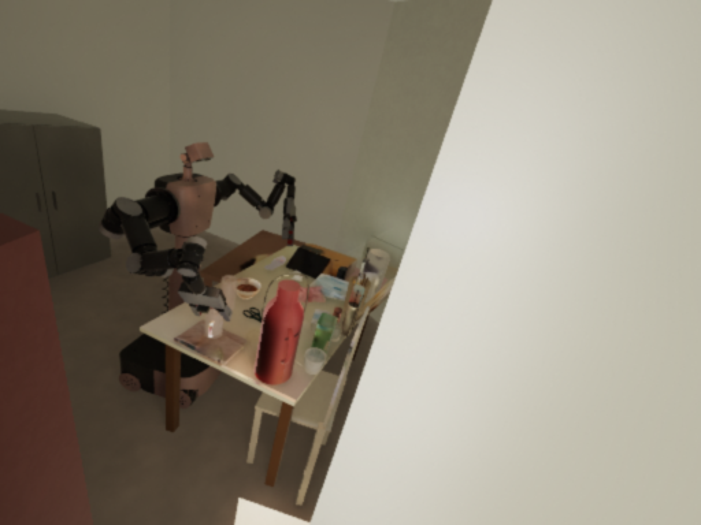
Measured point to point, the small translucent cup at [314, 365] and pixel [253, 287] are 67 centimetres apart.
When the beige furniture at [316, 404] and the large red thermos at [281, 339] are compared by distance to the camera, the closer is the large red thermos.
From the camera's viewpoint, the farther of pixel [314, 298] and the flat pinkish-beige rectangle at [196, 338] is pixel [314, 298].
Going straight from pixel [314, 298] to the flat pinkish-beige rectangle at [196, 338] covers 69 centimetres.
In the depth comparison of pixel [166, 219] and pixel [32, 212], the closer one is pixel [166, 219].
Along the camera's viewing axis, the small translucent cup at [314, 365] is 130 centimetres out.
